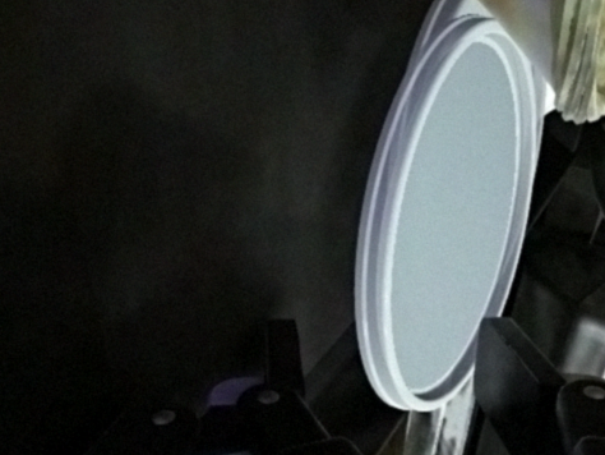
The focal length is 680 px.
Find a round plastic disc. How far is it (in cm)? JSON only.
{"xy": [460, 249], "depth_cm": 22.0}
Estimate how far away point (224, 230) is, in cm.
13.7
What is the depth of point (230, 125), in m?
0.126
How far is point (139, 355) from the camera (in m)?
0.126
